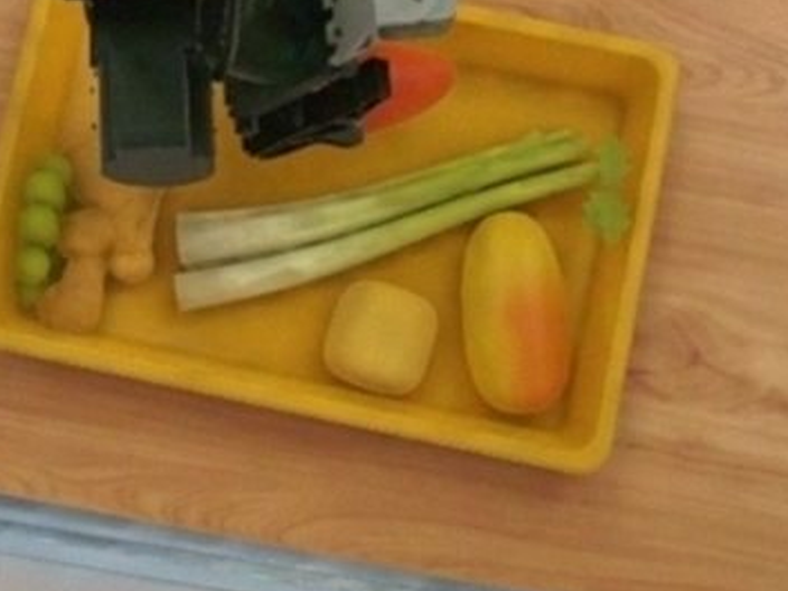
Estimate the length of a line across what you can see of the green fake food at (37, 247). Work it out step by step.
Physical span ~ 9.0 cm
Edges: (26, 304), (55, 156)
Span in the image = sqrt((55 - 26)**2 + (304 - 156)**2) = 151 px
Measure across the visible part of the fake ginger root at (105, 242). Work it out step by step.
Physical span ~ 5.5 cm
Edges: (58, 234), (149, 250)
Span in the image = sqrt((149 - 58)**2 + (250 - 234)**2) = 92 px
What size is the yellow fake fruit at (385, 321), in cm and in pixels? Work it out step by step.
Physical span ~ 6.1 cm
Edges: (364, 387), (397, 286)
Span in the image = sqrt((397 - 364)**2 + (387 - 286)**2) = 106 px
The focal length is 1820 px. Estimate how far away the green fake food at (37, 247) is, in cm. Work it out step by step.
Depth = focal length * physical span / span in the image = 1820 * 9.0 / 151 = 108.5 cm
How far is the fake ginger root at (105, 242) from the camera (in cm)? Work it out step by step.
Depth = focal length * physical span / span in the image = 1820 * 5.5 / 92 = 108.8 cm
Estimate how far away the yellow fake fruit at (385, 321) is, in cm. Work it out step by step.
Depth = focal length * physical span / span in the image = 1820 * 6.1 / 106 = 104.7 cm
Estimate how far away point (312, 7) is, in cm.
95.3
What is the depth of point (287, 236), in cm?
108.0
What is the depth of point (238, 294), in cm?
108.3
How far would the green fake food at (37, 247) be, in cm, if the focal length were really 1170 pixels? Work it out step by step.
Depth = focal length * physical span / span in the image = 1170 * 9.0 / 151 = 69.7 cm
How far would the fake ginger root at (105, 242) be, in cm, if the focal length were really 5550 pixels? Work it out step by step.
Depth = focal length * physical span / span in the image = 5550 * 5.5 / 92 = 331.8 cm
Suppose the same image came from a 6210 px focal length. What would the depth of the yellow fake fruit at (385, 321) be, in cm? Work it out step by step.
Depth = focal length * physical span / span in the image = 6210 * 6.1 / 106 = 357.4 cm
